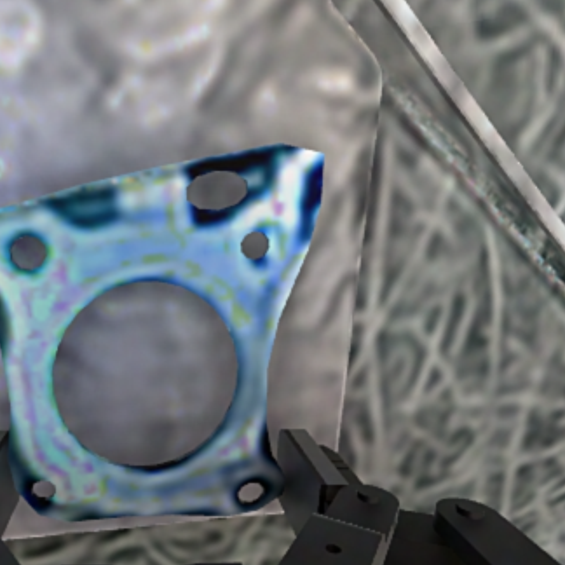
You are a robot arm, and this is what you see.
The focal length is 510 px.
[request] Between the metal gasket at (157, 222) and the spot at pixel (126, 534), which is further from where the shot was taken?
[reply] the spot at pixel (126, 534)
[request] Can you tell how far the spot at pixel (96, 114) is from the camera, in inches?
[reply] 5.3 inches
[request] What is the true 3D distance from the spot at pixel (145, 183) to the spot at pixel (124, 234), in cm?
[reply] 1.3 centimetres
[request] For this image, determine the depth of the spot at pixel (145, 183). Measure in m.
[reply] 0.121 metres
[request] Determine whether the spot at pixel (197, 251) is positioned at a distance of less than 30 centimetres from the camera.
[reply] yes
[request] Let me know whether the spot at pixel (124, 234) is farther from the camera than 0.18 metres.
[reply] no
